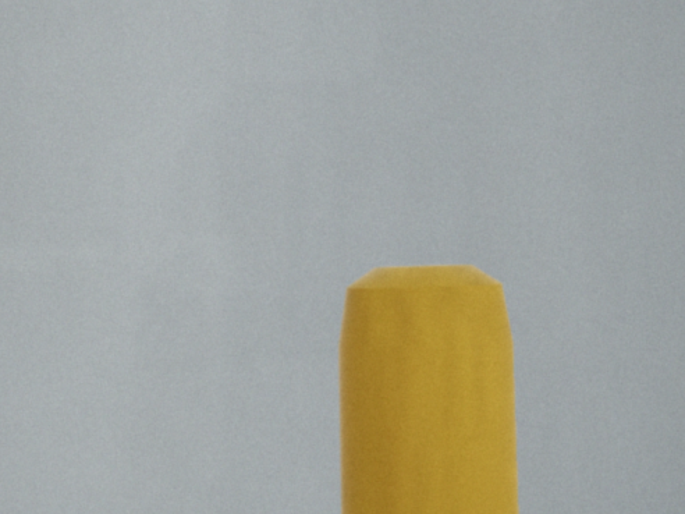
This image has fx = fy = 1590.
1. Estimate the distance between the camera and the point at (305, 407). A rough figure will do.
0.32 m
2. Please tell me the depth of the point at (485, 486) as seen from the camera. A rough figure will do.
0.16 m
3. distance from the point at (13, 176) to the point at (305, 407)? A rough figure will do.
0.08 m
4. Please tell me the depth of the point at (259, 369) as seen from the camera. A rough figure will do.
0.32 m
5. How far away does the point at (35, 84) sit from the point where this was shot? A rough figure will do.
0.33 m
